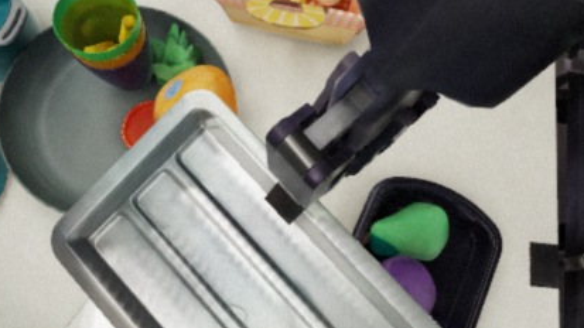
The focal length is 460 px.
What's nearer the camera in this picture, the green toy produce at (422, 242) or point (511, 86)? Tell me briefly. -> Should be point (511, 86).
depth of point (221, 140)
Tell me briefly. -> 27.2 centimeters from the camera.
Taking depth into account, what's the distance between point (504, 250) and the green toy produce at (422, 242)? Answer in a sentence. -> They're about 12.8 centimeters apart.
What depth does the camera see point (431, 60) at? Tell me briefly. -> Looks like 14.7 centimeters.
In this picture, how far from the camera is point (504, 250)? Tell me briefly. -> Roughly 51.3 centimeters.
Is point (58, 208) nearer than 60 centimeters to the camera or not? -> yep
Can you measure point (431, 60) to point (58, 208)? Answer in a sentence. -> I get 43.2 centimeters.
